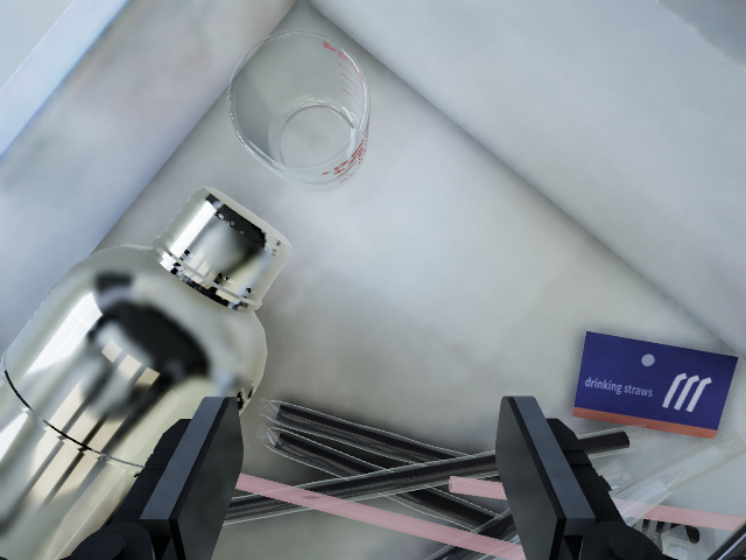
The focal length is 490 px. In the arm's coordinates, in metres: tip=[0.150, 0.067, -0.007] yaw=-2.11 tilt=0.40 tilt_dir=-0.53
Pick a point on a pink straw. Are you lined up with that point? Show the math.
Pink straw: at (319, 501)
Going straight down, the gripper lands at: (371, 365)
Error right in the picture ≈ -0.020 m
Error up in the picture ≈ -0.048 m
Picture right, in the arm's axes = (cos(yaw), sin(yaw)) = (cos(-2.11), sin(-2.11)) = (-0.513, -0.858)
Picture up, in the arm's axes = (-sin(yaw), cos(yaw)) = (0.858, -0.513)
Move = error right × picture right + error up × picture up = -0.020 × (-0.513, -0.858) + (-0.048) × (0.858, -0.513) = (-0.031, 0.042) m
Goal = tip + move = (0.150, 0.067) + (-0.031, 0.042) = (0.119, 0.109) m
Length of the move = √((-0.031)² + 0.042²) = 0.052 m
Lined up (within 0.02 m)? 0.052 ≥ 0.02, so no
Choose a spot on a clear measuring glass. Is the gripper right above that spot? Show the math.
Clear measuring glass: at (283, 76)
Going straight down, the gripper lands at: (371, 365)
Error right in the picture ≈ -0.031 m
Error up in the picture ≈ 0.108 m
Picture right, in the arm's axes = (cos(yaw), sin(yaw)) = (cos(-2.11), sin(-2.11)) = (-0.513, -0.858)
Picture up, in the arm's axes = (-sin(yaw), cos(yaw)) = (0.858, -0.513)
Move = error right × picture right + error up × picture up = -0.031 × (-0.513, -0.858) + 0.108 × (0.858, -0.513) = (0.109, -0.029) m
Goal = tip + move = (0.150, 0.067) + (0.109, -0.029) = (0.259, 0.038) m
Length of the move = √(0.109² + (-0.029)²) = 0.113 m
Lined up (within 0.02 m)? 0.113 ≥ 0.02, so no
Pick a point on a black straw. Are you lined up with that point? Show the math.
Black straw: at (476, 467)
Going straight down, the gripper lands at: (371, 365)
Error right in the picture ≈ 0.041 m
Error up in the picture ≈ -0.037 m
Picture right, in the arm's axes = (cos(yaw), sin(yaw)) = (cos(-2.11), sin(-2.11)) = (-0.513, -0.858)
Picture up, in the arm's axes = (-sin(yaw), cos(yaw)) = (0.858, -0.513)
Move = error right × picture right + error up × picture up = 0.041 × (-0.513, -0.858) + (-0.037) × (0.858, -0.513) = (-0.053, -0.016) m
Goal = tip + move = (0.150, 0.067) + (-0.053, -0.016) = (0.097, 0.051) m
Length of the move = √((-0.053)² + (-0.016)²) = 0.055 m
Lined up (within 0.02 m)? 0.055 ≥ 0.02, so no
